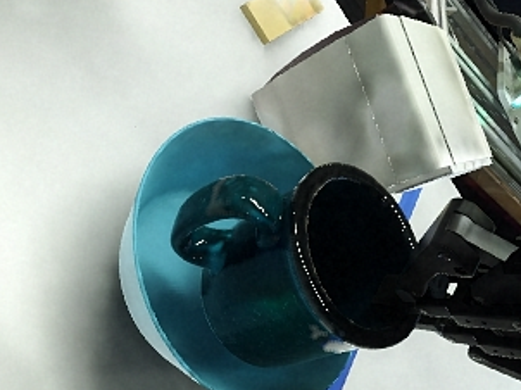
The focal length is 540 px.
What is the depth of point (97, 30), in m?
0.36
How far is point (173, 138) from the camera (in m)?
0.29
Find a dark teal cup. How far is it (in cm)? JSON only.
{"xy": [263, 270], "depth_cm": 27.5}
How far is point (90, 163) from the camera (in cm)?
32.3
